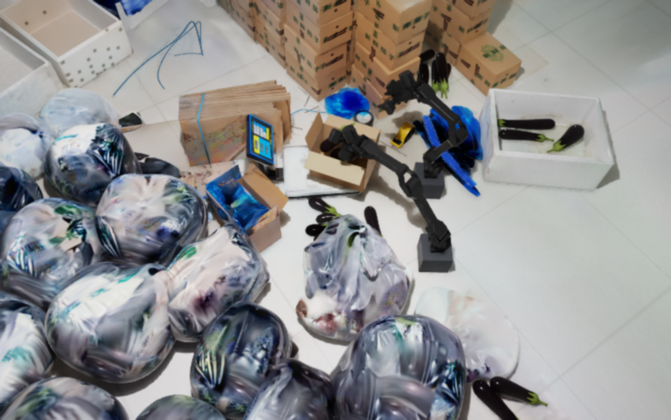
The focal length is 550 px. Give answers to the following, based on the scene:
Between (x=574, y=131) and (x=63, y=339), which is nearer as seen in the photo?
(x=63, y=339)

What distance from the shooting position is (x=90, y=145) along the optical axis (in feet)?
8.43

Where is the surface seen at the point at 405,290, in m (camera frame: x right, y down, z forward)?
(0.308, 0.354, 2.425)

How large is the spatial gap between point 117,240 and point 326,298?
91.1 centimetres

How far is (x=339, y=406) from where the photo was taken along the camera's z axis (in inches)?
82.67

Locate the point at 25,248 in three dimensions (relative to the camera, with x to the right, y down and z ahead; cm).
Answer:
(-123.0, 15.4, 220.0)

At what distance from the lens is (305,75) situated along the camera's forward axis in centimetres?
314.5

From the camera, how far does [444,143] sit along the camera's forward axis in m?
2.54

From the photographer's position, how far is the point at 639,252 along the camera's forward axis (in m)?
2.74

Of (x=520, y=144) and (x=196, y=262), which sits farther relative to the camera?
(x=520, y=144)

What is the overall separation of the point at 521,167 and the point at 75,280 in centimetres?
212.4

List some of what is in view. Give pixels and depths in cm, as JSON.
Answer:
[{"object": "platform scale", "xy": [293, 187], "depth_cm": 277.9}, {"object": "white foam box", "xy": [553, 165], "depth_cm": 277.7}, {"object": "container", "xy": [239, 192], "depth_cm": 265.3}, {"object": "brown box", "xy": [475, 60], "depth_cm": 319.2}]

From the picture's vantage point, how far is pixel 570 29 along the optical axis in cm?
360.3

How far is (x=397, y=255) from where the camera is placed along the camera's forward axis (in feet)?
8.84

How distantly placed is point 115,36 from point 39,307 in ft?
5.52

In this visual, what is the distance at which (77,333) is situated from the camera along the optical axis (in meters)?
2.05

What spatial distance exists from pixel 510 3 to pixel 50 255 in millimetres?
3183

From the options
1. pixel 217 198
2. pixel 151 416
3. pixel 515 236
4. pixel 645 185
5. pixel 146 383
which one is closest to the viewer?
pixel 151 416
